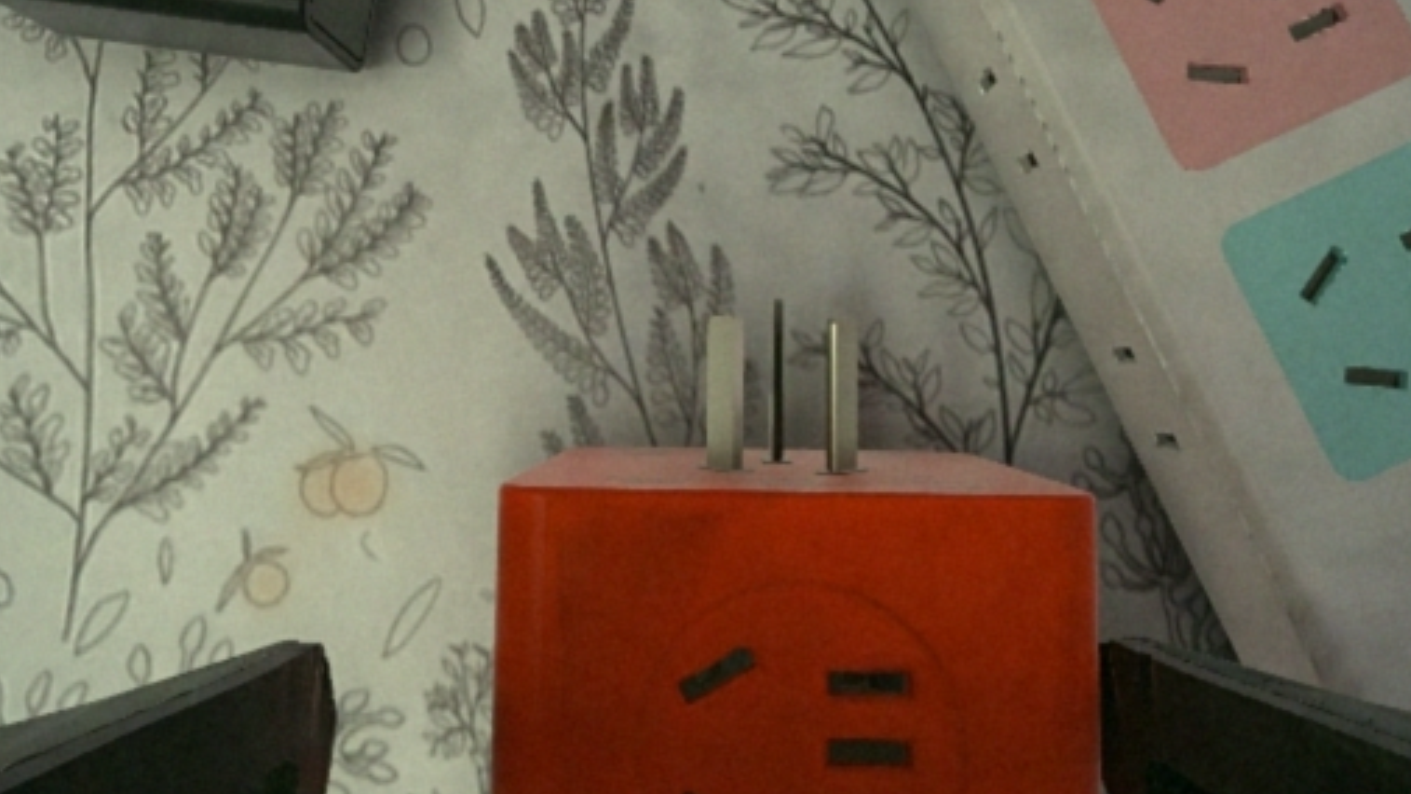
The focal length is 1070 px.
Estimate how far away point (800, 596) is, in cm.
10.2
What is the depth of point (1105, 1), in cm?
13.6
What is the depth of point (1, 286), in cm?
16.9
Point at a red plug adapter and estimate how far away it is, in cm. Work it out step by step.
Pixel: (769, 636)
Edges: (495, 624), (1098, 624)
Span in pixels = 1098 - 495 = 603 px
True span ~ 5.7 cm
Distance from the camera = focal length * true span / span in pixels = 1070 * 5.7 / 603 = 10.1 cm
